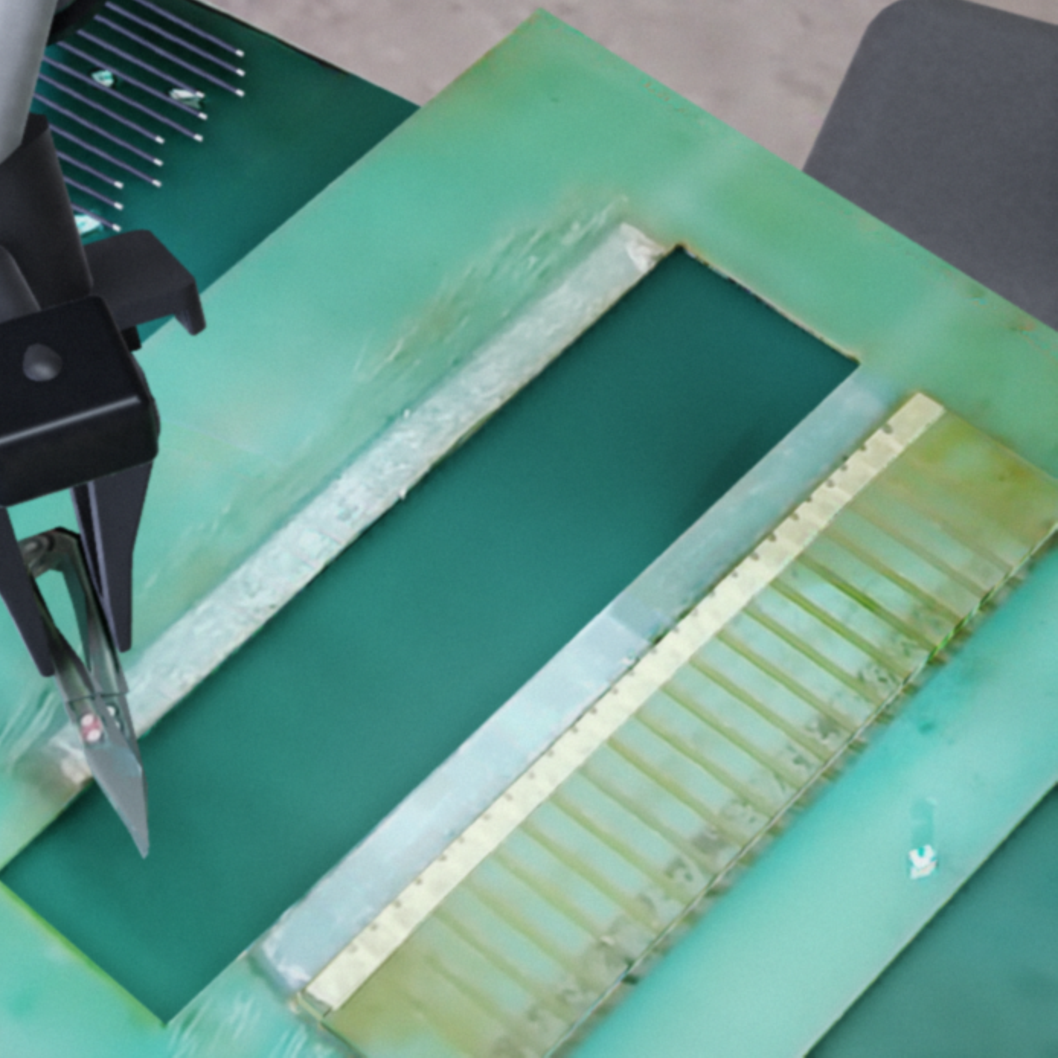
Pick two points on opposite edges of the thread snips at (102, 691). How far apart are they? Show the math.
True size ≈ 1.8 cm
Opposite edges: (62, 704), (126, 684)
Size in the image = sqrt((126 - 62)^2 + (704 - 684)^2) = 67 px
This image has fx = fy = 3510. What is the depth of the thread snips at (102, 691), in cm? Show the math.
Distance = focal length * true size / size in the image = 3510 * 1.8 / 67 = 94.3 cm
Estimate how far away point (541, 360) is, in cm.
107.2
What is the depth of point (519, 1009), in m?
0.93
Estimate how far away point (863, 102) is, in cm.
185.5
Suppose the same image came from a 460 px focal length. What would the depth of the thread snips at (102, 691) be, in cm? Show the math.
Distance = focal length * true size / size in the image = 460 * 1.8 / 67 = 12.4 cm
